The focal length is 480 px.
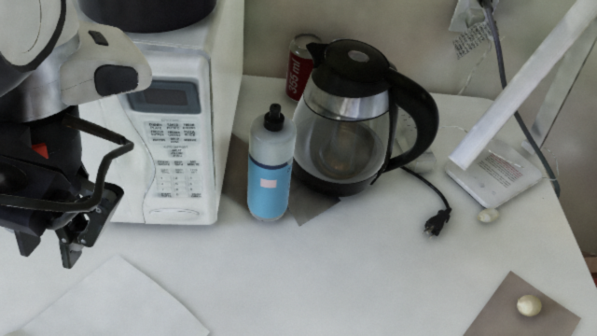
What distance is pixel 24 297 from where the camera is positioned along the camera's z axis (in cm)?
63.2

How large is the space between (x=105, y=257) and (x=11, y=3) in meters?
0.536

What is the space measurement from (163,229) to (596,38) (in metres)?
0.683

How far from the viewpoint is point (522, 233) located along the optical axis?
0.790m

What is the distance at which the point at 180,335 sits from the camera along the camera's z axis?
618 millimetres

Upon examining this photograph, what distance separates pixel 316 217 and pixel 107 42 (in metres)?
0.483

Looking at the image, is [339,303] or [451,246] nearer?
[339,303]

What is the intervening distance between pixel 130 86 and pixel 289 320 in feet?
1.352

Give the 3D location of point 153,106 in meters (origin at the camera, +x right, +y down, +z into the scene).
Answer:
(-0.160, -0.068, 0.535)

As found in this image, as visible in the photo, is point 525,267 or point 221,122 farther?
point 525,267

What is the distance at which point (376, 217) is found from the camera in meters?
0.780

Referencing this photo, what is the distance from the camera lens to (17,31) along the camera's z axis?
0.216 meters

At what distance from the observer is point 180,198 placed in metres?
0.662

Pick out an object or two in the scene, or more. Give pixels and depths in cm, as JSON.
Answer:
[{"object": "blue dish soap bottle", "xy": [265, 161], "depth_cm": 64.4}, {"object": "glass electric kettle", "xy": [351, 77], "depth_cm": 66.0}]

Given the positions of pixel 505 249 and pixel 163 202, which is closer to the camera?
pixel 163 202

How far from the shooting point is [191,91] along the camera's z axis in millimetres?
522

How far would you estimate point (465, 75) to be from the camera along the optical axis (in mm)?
997

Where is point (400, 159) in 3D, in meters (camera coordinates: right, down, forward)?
(0.161, -0.014, 0.764)
